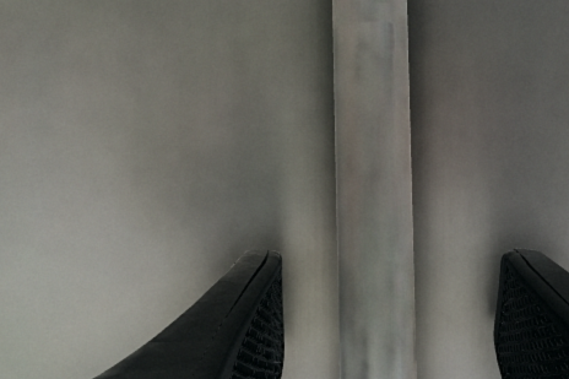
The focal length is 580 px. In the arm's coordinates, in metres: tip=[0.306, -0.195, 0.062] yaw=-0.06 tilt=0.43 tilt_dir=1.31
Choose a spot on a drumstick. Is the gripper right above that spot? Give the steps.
Drumstick: pixel (369, 39)
Where the gripper would land: (386, 295)
Offset right in the image ≈ -0.005 m
Offset up in the image ≈ 0.048 m
Image right, in the arm's axes = (cos(yaw), sin(yaw)) = (cos(-0.06), sin(-0.06)) = (0.998, -0.060)
Image up, in the arm's axes = (-sin(yaw), cos(yaw)) = (0.060, 0.998)
Move = offset right × image right + offset up × image up = -0.005 × (0.998, -0.060) + 0.048 × (0.060, 0.998) = (-0.002, 0.048) m
Target = tip + move = (0.306, -0.195) + (-0.002, 0.048) = (0.304, -0.147) m
Length of the move = √((-0.002)² + 0.048²) = 0.048 m
Lined up (within 0.02 m)? 0.048 ≥ 0.02, so no
